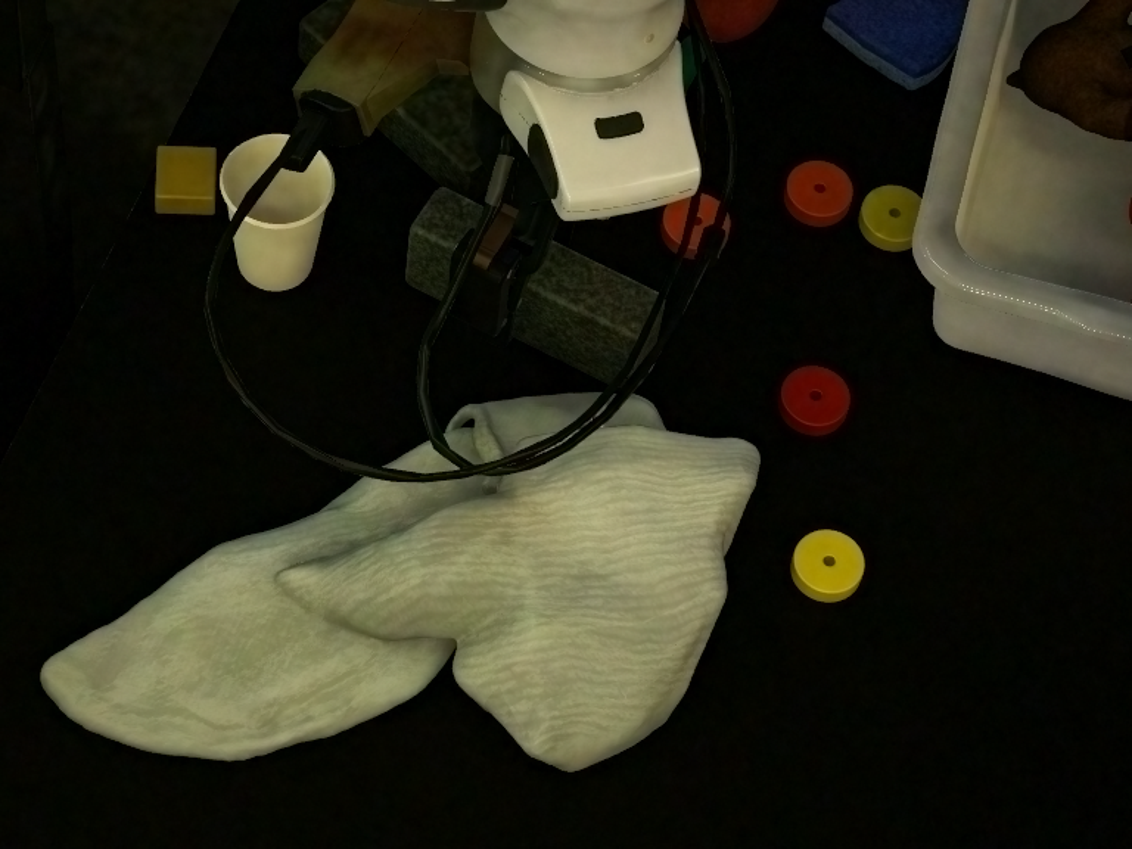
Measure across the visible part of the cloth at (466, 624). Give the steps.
Physical size: about 30.3 cm
Opposite edges: (103, 736), (731, 543)
Size in pixels = sqrt((731 - 103)^2 + (736 - 543)^2) = 657 px
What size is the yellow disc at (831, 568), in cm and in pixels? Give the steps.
Physical size: about 3.5 cm
Opposite edges: (794, 549), (859, 582)
Size in pixels = sqrt((859 - 794)^2 + (582 - 549)^2) = 73 px
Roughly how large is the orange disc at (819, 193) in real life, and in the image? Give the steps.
Physical size: about 3.5 cm
Opposite edges: (785, 185), (851, 201)
Size in pixels = sqrt((851 - 785)^2 + (201 - 185)^2) = 68 px
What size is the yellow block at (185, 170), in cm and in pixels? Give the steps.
Physical size: about 3.5 cm
Opposite edges: (184, 213), (187, 146)
Size in pixels = sqrt((187 - 184)^2 + (213 - 146)^2) = 67 px
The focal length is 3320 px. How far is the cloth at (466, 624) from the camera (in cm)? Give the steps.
Distance = focal length * physical size / size in pixels = 3320 * 30.3 / 657 = 153.1 cm
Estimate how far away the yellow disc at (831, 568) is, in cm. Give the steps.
Distance = focal length * physical size / size in pixels = 3320 * 3.5 / 73 = 159.2 cm
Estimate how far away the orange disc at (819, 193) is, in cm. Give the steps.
Distance = focal length * physical size / size in pixels = 3320 * 3.5 / 68 = 170.9 cm
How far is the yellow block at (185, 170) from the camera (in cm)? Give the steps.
Distance = focal length * physical size / size in pixels = 3320 * 3.5 / 67 = 173.4 cm
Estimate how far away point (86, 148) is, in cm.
257.7
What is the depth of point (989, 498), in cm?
164.2
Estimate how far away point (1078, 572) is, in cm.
162.5
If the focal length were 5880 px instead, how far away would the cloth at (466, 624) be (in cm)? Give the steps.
Distance = focal length * physical size / size in pixels = 5880 * 30.3 / 657 = 271.2 cm
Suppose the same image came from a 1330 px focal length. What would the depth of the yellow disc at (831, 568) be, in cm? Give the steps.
Distance = focal length * physical size / size in pixels = 1330 * 3.5 / 73 = 63.8 cm
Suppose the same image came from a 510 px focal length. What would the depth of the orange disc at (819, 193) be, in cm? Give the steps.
Distance = focal length * physical size / size in pixels = 510 * 3.5 / 68 = 26.2 cm
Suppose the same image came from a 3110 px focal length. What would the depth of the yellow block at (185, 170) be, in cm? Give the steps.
Distance = focal length * physical size / size in pixels = 3110 * 3.5 / 67 = 162.5 cm
